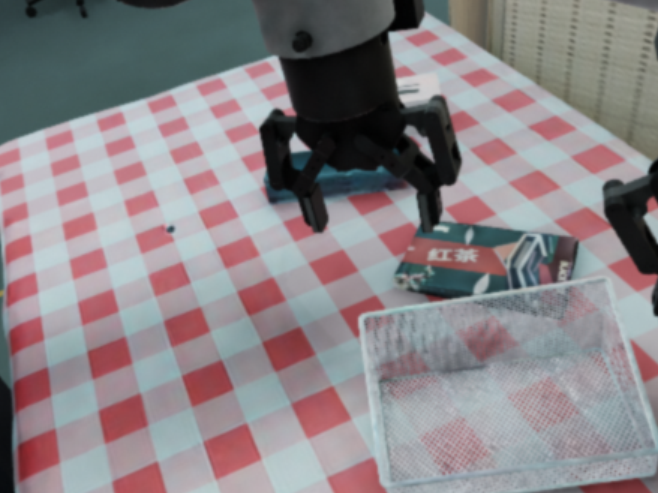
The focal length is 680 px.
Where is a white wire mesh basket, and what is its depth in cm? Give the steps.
Location: (540, 466)
Opposite edges: (496, 292), (525, 492)
Size in pixels = √((525 - 496)² + (492 - 292)²) = 202 px
Physical size ≈ 14.9 cm
Depth = focal length · physical size / size in pixels = 680 · 14.9 / 202 = 50.2 cm
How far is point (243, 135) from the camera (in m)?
0.93
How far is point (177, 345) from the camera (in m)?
0.66
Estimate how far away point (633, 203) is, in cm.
39.0
